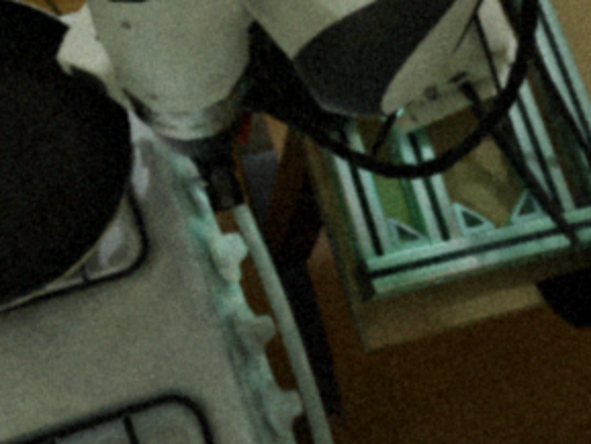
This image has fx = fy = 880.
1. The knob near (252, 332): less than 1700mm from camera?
Yep.
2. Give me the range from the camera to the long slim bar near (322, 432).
854mm.
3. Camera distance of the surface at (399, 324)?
939mm.
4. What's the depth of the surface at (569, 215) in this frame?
963mm.
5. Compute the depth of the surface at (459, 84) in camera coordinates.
967mm.
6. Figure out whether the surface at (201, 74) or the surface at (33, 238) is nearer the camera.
The surface at (201, 74).
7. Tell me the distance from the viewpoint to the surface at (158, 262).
726mm.
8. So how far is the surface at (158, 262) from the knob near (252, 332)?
103mm.
